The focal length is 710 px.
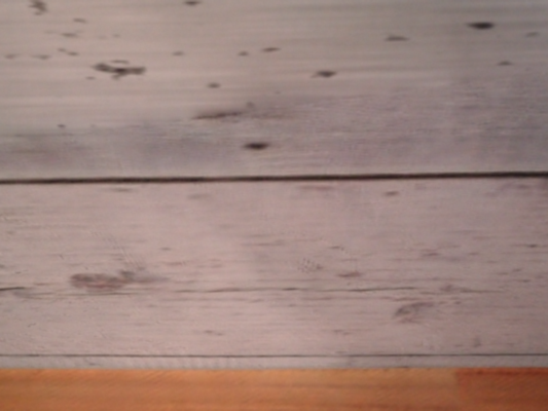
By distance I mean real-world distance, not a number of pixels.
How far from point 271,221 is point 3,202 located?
1.99 inches

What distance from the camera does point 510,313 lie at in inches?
7.24

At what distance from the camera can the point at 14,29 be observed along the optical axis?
91 millimetres

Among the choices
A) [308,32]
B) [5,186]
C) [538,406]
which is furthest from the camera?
[538,406]

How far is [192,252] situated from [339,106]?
0.191 feet

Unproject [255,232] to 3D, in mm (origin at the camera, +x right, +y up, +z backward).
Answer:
(-4, -5, -142)

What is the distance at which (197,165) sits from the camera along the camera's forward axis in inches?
4.73

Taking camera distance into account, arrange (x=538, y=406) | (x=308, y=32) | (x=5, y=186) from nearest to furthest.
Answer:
1. (x=308, y=32)
2. (x=5, y=186)
3. (x=538, y=406)

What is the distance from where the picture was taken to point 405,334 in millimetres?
199

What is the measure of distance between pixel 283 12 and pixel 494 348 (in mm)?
153

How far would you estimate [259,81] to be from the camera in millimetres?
100

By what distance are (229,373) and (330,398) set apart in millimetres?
33

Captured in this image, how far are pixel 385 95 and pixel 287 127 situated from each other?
0.054ft

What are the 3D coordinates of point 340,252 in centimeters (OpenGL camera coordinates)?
(1.4, -1.0, -15.1)

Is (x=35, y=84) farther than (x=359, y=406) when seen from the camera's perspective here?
No

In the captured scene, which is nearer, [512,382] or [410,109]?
[410,109]

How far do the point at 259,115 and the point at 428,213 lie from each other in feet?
0.146

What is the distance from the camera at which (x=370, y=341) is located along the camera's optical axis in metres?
0.204

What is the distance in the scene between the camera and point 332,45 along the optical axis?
0.094m

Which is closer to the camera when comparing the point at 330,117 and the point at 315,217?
the point at 330,117

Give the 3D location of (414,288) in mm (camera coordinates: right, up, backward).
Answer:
(33, -20, -168)

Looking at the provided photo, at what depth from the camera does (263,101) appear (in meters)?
0.104

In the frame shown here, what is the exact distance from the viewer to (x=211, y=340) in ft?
0.669
